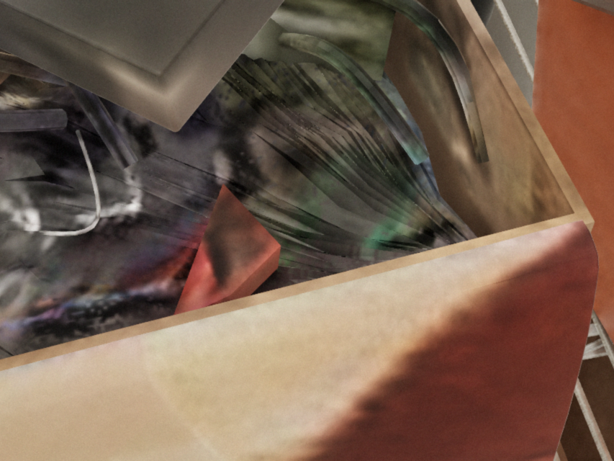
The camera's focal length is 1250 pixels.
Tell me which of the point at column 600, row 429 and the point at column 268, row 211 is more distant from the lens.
the point at column 600, row 429
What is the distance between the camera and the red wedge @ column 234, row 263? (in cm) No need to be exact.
approximately 30 centimetres
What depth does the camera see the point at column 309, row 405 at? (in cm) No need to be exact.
approximately 28 centimetres
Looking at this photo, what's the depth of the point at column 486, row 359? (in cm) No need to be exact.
approximately 29 centimetres
